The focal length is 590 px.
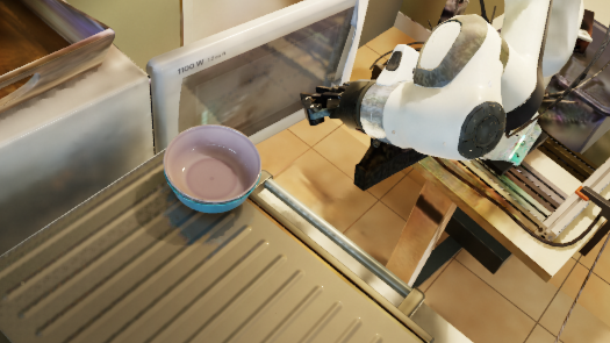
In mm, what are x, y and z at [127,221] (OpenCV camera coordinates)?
(-208, 58, 706)

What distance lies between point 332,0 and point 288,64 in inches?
5.08

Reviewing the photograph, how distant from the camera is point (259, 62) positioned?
0.949 meters

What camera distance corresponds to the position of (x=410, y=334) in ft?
2.185

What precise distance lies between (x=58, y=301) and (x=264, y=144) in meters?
1.786

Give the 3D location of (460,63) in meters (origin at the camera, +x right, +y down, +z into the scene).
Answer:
(0.181, -0.125, 0.680)

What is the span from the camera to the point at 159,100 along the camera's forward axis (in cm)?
85.3

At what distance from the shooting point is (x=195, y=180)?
2.427 feet

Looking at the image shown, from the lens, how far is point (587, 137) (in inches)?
54.68

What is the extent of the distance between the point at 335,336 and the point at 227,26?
5.006ft

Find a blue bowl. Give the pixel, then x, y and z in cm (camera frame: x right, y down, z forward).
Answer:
(217, 207), at (-10.1, 4.2, 69.9)

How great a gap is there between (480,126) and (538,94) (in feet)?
0.480

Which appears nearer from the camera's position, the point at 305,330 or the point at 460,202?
the point at 305,330

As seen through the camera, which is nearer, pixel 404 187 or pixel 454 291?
pixel 454 291

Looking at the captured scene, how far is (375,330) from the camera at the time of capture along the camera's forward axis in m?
0.663

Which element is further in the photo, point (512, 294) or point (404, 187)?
point (404, 187)

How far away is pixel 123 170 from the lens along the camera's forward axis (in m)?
0.886

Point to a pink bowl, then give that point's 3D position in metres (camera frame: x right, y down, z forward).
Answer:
[225,159], at (-0.101, -0.015, 0.766)

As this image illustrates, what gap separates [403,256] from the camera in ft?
5.433
